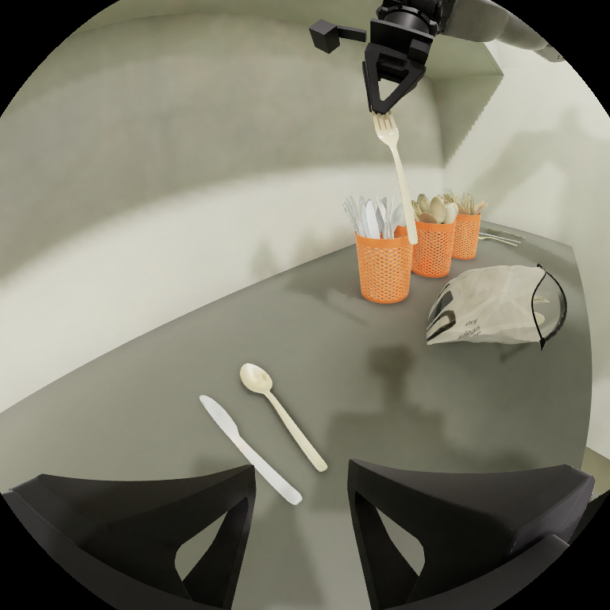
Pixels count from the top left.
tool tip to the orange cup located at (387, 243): 30.7 centimetres
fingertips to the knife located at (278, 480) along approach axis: 9.8 centimetres
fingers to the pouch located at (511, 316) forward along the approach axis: 10.0 centimetres
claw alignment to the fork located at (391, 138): 9.3 centimetres to the right; 25.6 centimetres up
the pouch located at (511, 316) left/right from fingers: 20.6 centimetres to the right
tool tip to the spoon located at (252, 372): 21.3 centimetres
